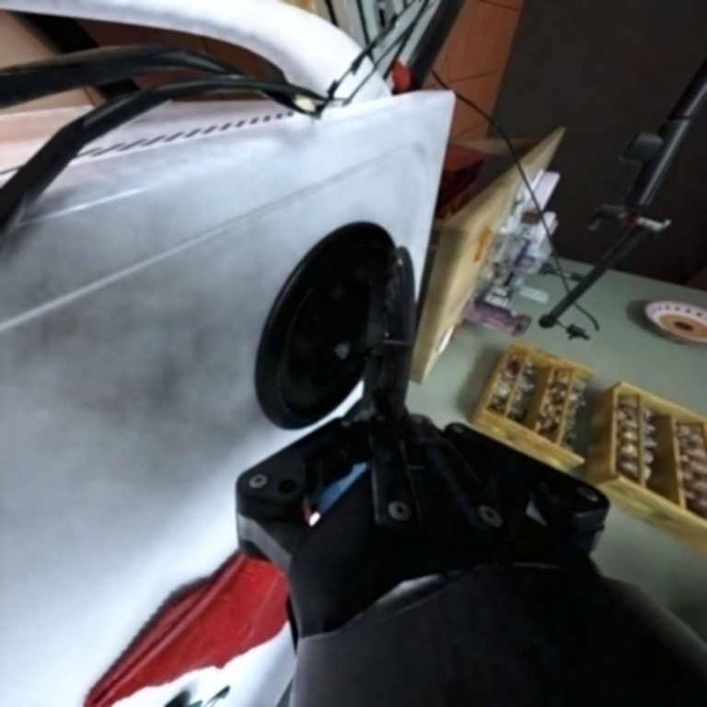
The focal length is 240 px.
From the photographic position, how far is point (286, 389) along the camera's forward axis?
0.660ft

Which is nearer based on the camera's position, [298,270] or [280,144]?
[280,144]

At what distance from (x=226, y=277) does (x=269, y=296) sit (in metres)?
0.027

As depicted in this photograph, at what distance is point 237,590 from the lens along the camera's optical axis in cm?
26.0

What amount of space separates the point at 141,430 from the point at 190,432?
24 mm

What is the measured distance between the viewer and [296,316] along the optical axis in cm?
20.6

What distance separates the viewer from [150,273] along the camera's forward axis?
0.084 meters

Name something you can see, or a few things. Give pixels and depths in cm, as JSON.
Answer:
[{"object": "red cloth", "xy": [231, 618], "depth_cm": 25.2}]

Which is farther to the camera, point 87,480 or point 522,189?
point 522,189

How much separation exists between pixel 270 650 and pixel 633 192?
41.03 inches

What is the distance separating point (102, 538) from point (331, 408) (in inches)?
6.95

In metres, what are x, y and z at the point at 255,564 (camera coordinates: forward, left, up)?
(0.276, 0.113, -0.243)

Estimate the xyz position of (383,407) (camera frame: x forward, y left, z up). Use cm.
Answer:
(13.8, -1.7, -3.1)

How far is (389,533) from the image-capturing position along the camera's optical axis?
60 millimetres

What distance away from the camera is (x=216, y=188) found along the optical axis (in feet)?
0.278

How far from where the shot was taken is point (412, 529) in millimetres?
60

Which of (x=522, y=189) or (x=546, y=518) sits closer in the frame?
(x=546, y=518)

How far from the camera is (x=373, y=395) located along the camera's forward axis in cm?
15.7
